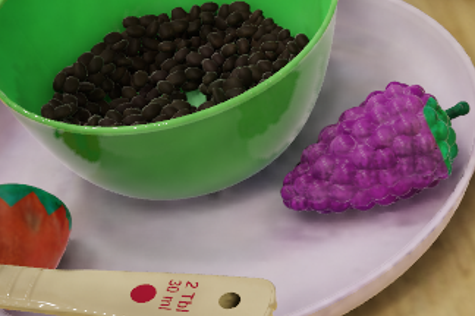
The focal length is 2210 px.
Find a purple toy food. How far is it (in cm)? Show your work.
Location: (383, 158)
Endpoints: (284, 203), (469, 104)
Span in pixels = sqrt((469 - 284)^2 + (203 - 104)^2) = 210 px
True span: about 8.8 cm
Distance = focal length * true span / span in pixels = 2210 * 8.8 / 210 = 92.6 cm
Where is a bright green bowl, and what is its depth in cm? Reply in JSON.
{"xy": [135, 16], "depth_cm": 102.1}
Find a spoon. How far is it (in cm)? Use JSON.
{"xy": [163, 305], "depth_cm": 82.2}
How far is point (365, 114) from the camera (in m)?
0.915
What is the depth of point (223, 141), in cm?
90.9
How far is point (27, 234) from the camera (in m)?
0.912
